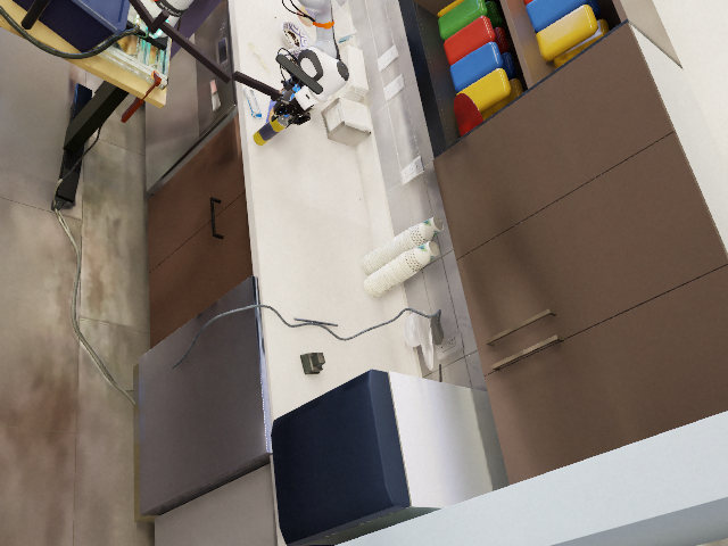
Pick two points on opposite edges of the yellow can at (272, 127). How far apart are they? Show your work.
True size ≈ 15.4 cm
Edge pixels: (254, 142), (286, 117)
Size in pixels = √((286 − 254)² + (142 − 117)²) = 41 px
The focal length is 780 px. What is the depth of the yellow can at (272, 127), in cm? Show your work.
Distance = focal length × true size / size in pixels = 780 × 15.4 / 41 = 293.0 cm
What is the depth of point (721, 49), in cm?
226.8
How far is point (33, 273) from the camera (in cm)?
302.7
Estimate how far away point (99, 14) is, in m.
2.453
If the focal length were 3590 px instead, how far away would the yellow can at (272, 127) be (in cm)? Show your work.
Distance = focal length × true size / size in pixels = 3590 × 15.4 / 41 = 1348.4 cm
